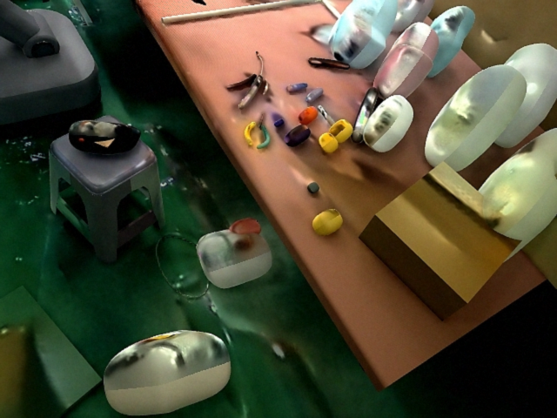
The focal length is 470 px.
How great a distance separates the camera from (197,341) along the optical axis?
1677 millimetres

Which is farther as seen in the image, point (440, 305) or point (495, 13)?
point (495, 13)

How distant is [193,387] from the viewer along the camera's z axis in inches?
64.52

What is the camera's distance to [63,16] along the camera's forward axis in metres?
2.39

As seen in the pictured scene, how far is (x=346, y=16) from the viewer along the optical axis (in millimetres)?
1980

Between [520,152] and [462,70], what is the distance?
2.581 ft

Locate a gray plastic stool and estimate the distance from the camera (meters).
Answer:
(83, 170), 1.688 meters

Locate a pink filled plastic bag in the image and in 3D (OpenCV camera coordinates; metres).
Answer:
[406, 52], at (0.487, -0.597, 1.815)

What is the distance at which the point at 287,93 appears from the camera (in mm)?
1839

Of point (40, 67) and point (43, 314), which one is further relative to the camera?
point (40, 67)

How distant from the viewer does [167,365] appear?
1.59 metres

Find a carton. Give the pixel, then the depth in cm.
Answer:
(444, 210), 150.1 cm

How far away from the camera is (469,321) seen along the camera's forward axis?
57.29 inches

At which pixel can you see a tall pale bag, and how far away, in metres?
(480, 94), 1.666 metres

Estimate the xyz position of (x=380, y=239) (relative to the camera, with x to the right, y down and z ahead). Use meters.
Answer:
(0.314, 0.095, 1.457)

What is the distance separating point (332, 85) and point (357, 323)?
1.01 meters

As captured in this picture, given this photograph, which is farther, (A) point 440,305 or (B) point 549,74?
(B) point 549,74

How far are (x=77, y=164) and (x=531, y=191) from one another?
152.4cm

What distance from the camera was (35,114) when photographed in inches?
85.61

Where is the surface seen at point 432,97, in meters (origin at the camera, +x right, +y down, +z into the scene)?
(0.667, -0.479, 2.051)

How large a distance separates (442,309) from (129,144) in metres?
1.20
